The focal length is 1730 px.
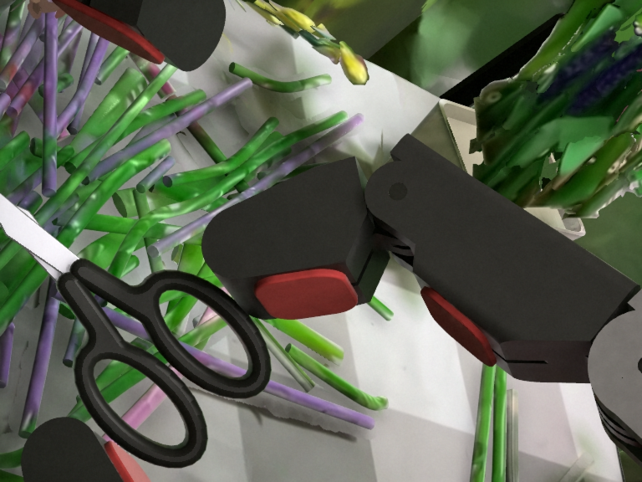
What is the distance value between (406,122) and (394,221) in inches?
18.30

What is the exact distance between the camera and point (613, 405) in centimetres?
49.6

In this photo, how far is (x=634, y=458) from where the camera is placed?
526 mm

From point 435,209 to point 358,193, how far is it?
0.026 m

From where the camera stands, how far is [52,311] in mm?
711

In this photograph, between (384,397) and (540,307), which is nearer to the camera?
(540,307)

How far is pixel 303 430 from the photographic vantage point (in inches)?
31.19

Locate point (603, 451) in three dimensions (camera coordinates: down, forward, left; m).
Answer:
(0.116, 0.954, -0.155)

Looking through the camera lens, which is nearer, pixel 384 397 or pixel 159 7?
pixel 159 7

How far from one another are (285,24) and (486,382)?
214 millimetres

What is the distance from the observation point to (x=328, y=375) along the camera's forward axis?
816 mm

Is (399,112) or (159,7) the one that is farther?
(399,112)

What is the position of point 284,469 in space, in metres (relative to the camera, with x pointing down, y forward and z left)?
(0.102, 0.770, 0.016)

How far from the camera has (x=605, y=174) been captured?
0.888m

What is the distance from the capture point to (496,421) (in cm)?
89.2

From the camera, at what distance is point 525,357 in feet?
1.721

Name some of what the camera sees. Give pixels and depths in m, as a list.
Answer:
- purple straw [200, 226]: 0.779 m
- black handled scissors [99, 335]: 0.564 m
- green straw [104, 195]: 0.753 m

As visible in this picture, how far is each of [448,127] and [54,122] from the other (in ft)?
0.797
